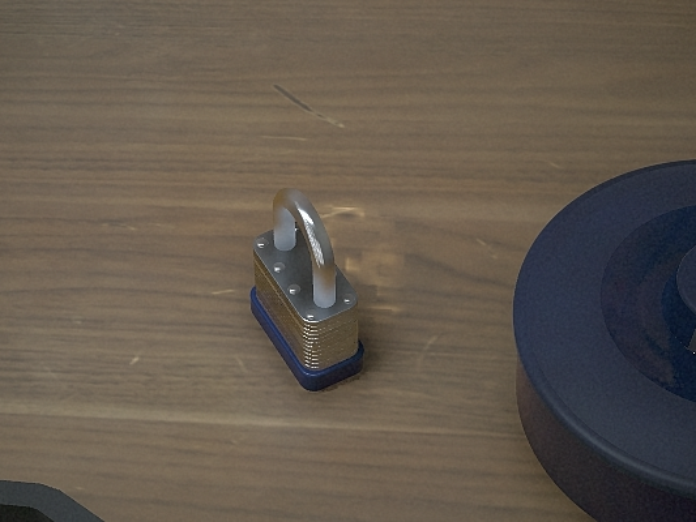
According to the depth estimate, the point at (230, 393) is 0.81 m from the camera.
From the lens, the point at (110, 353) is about 0.82 m away.
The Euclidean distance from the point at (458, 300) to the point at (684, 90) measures 0.15 m.
